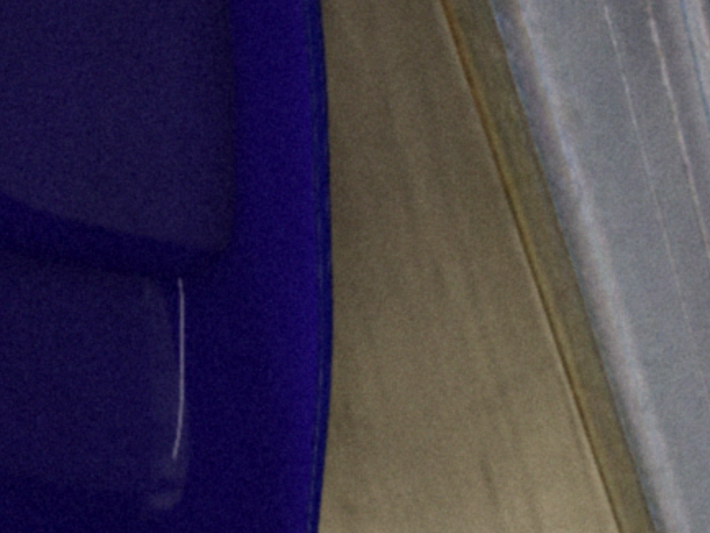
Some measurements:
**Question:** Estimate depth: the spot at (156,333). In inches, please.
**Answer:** about 9.6 in

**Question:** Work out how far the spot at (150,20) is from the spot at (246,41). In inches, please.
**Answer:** about 1.1 in

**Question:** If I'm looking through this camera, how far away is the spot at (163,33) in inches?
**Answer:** about 8.3 in

